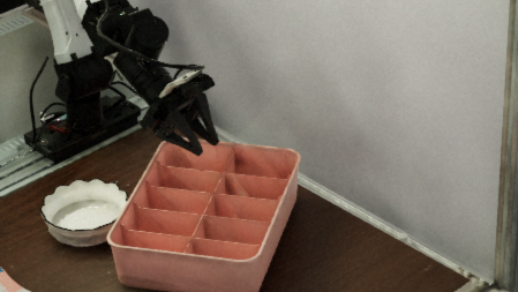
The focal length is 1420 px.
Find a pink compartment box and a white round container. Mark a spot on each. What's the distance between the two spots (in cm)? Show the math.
Pink compartment box: pixel (229, 236), depth ≈ 218.1 cm
White round container: pixel (94, 201), depth ≈ 231.2 cm
Difference across the image ≈ 23.1 cm
Depth difference = 231.2 - 218.1 = 13.1 cm
Straight-line distance = √(difference across the image² + depth difference²) = √(23.1² + 13.1²) = 26.6 cm
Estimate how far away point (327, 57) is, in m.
2.28
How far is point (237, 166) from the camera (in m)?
2.33
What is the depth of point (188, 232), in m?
2.20
